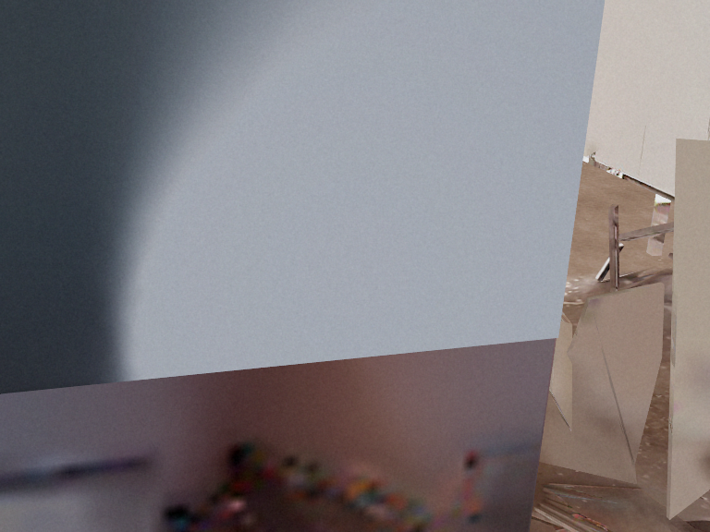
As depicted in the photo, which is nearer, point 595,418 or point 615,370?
point 615,370

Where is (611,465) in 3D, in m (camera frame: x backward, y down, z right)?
(-2.577, 0.622, 0.800)

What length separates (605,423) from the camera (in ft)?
7.961

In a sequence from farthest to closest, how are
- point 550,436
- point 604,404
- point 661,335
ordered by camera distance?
point 550,436 → point 604,404 → point 661,335

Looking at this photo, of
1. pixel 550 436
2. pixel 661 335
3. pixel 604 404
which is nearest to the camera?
pixel 661 335

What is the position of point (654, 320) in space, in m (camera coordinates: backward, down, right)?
(-2.168, 0.144, 0.785)

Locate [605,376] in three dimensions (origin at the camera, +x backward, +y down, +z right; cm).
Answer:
(-228.8, 30.6, 69.5)

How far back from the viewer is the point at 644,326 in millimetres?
2172

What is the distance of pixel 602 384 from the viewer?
7.584 ft

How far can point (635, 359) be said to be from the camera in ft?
7.317

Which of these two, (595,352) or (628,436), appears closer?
(595,352)

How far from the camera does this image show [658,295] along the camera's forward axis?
2.126m

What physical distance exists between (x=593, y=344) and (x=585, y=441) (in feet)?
1.520

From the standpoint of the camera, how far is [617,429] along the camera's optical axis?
244.1cm

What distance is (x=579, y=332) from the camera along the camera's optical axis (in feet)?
7.147

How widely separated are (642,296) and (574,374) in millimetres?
315

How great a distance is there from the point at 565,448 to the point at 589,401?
0.837 ft

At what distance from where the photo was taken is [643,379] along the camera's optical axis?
227.3cm

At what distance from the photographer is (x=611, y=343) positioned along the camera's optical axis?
7.179 ft

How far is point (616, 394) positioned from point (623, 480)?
47.0 centimetres

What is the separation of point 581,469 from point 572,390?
0.391m

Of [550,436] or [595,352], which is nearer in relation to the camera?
[595,352]

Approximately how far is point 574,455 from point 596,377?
395 millimetres
